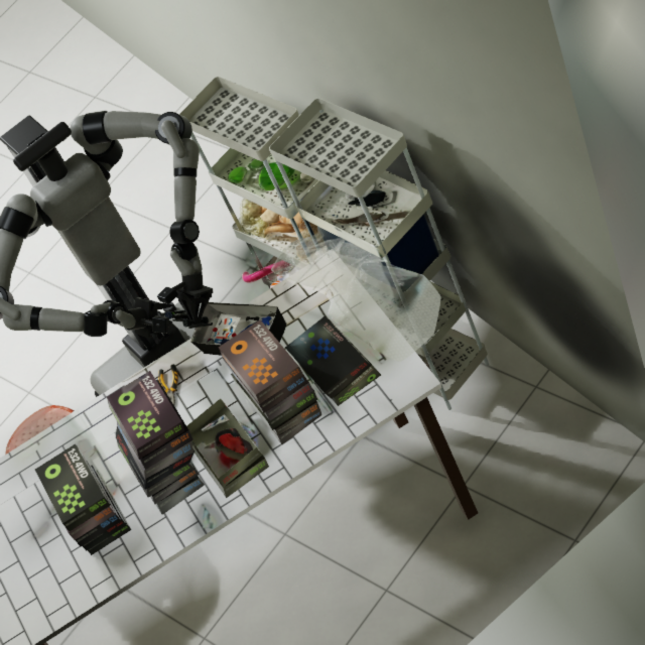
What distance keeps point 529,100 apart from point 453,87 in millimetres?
367

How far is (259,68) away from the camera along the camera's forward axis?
544.1 cm

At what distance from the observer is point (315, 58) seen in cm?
492.4

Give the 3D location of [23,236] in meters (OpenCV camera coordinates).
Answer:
(-0.811, -0.234, 4.501)

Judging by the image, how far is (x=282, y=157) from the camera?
4.53 meters

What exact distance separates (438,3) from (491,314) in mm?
1509

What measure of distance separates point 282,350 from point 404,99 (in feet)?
2.62

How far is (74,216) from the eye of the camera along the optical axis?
4.65 m

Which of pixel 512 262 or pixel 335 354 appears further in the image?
pixel 512 262

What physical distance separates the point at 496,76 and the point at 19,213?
1.37 metres

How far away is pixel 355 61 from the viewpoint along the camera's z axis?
467.0cm

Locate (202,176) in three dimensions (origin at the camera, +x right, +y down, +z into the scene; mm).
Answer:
(-446, -539, 6144)

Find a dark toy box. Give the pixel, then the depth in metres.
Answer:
(65, 471), 4.322 metres

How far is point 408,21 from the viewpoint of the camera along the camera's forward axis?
4.16 meters

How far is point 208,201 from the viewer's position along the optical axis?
6055 millimetres

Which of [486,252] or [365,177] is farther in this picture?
[486,252]

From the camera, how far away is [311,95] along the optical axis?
17.026ft

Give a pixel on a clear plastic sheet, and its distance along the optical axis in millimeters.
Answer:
(352, 272), 4641 millimeters
